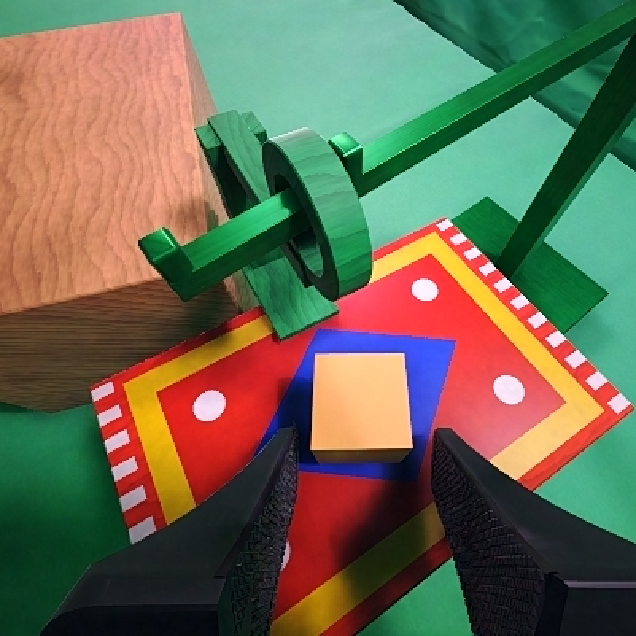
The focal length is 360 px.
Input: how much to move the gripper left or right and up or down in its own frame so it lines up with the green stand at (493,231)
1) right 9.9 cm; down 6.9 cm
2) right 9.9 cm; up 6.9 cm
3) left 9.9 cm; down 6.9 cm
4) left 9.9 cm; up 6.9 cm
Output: 2
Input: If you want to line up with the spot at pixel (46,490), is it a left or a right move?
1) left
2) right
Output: 1
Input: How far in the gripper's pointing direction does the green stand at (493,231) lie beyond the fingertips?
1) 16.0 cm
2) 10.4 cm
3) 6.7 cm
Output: 1
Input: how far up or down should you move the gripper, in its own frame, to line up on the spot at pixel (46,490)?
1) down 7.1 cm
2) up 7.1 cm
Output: 1
